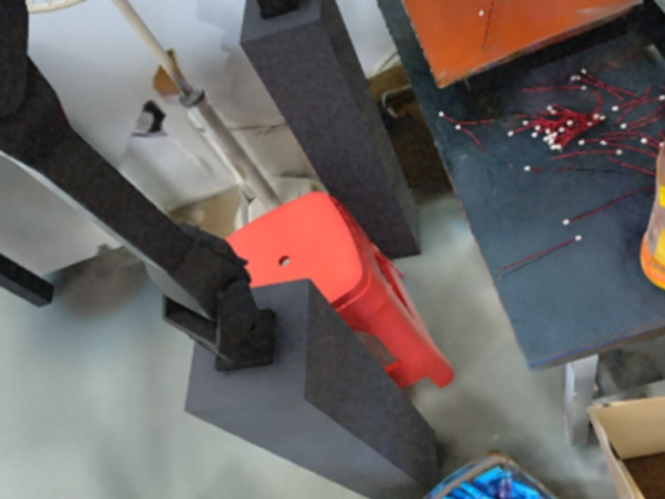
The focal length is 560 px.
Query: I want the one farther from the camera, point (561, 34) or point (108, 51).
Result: Point (108, 51), by depth.
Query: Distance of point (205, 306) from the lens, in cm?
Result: 49.3 centimetres or so.
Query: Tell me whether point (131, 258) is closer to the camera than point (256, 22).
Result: No.
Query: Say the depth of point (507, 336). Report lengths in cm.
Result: It's 126.6 centimetres away.
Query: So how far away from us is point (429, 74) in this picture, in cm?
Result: Its depth is about 72.7 centimetres.
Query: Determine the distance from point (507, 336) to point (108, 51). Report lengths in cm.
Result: Just about 113.1 centimetres.
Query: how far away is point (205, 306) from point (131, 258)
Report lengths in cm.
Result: About 145.2 centimetres, straight-line.
